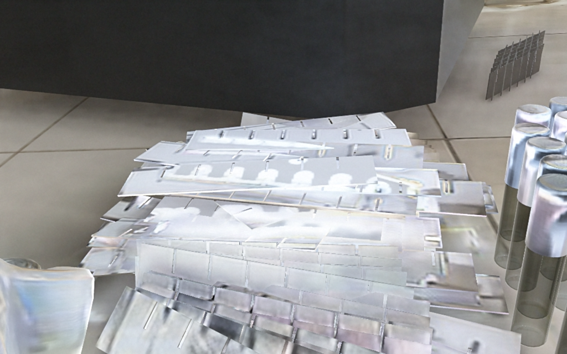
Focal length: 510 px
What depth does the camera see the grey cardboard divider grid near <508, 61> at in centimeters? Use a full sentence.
The range from the camera to the grey cardboard divider grid near <508, 61> is 56.6 cm.
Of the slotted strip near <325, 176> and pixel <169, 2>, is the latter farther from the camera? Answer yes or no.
Yes
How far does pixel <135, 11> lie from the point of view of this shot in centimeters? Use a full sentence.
In camera coordinates, pixel <135, 11> has a depth of 43.6 cm.
